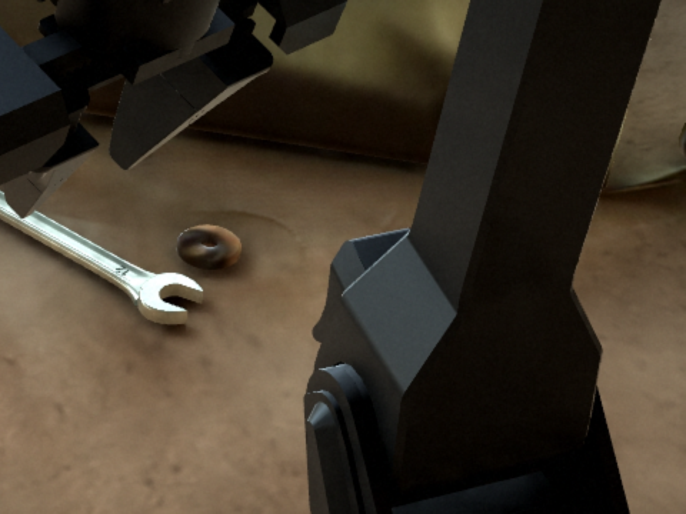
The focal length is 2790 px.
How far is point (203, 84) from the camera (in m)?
1.056
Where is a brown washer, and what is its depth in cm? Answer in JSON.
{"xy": [207, 239], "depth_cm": 111.1}
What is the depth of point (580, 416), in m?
0.847
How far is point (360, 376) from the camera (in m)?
0.835
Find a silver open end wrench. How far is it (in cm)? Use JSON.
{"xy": [129, 281], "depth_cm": 108.2}
